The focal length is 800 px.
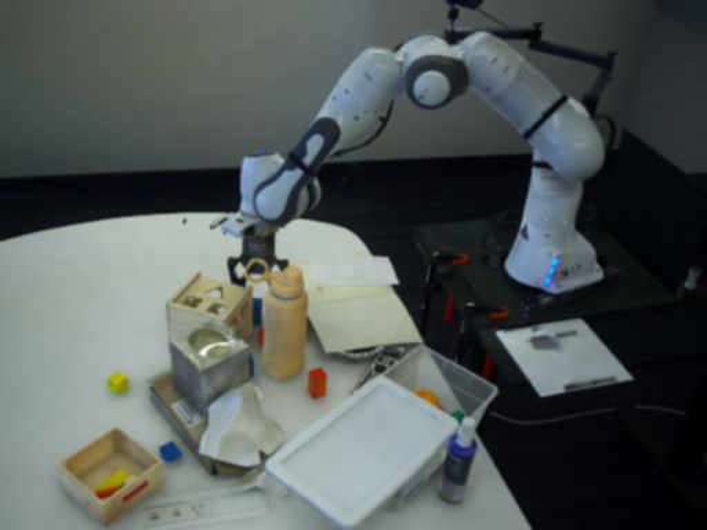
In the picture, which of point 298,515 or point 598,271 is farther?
point 598,271

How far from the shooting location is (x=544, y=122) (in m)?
1.557

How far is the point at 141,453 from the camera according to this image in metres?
1.482

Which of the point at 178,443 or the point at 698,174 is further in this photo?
the point at 698,174

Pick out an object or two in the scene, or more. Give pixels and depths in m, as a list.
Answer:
- white paper (354,268): 2.043 m
- white square board (551,352): 1.650 m
- white bin lid (344,474): 1.383 m
- grey box (211,345): 1.535 m
- cream book (327,313): 1.872 m

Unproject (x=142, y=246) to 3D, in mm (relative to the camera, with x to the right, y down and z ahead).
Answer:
(-561, -50, 2128)

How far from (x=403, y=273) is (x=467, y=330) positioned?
1.721 meters

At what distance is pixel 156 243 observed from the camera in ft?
7.036

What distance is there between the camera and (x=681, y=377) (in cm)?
302.3

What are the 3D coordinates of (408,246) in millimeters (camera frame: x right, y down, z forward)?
(249, -85, 3642)

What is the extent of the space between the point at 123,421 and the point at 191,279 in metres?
0.348

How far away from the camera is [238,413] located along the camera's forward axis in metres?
1.504

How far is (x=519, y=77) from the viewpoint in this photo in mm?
1532

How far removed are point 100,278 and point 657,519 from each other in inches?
70.73

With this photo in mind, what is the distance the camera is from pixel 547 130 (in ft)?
5.117

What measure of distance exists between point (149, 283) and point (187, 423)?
1.809ft

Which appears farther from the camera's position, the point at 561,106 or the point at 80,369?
the point at 80,369

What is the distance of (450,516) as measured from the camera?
1.470 metres
